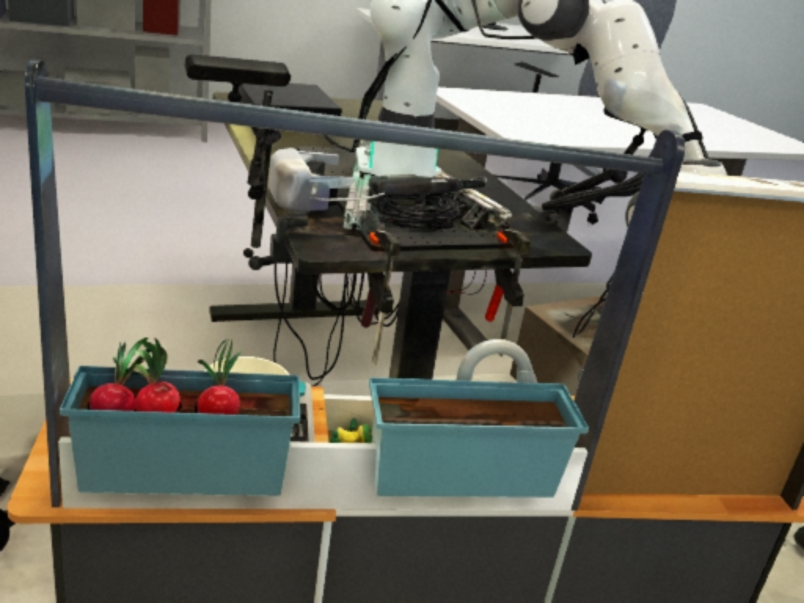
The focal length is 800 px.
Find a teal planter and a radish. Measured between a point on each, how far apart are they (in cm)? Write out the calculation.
Teal planter: at (412, 453), depth ≈ 95.2 cm
Radish: at (223, 402), depth ≈ 92.0 cm
Difference across the image ≈ 22.7 cm
Depth difference = 95.2 − 92.0 = 3.2 cm
Straight-line distance = √(difference across the image² + depth difference²) = √(22.7² + 3.2²) = 22.9 cm
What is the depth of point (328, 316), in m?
2.703
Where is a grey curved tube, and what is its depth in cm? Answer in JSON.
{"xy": [512, 349], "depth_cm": 103.0}
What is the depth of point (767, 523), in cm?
115.7
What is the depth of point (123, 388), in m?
0.909
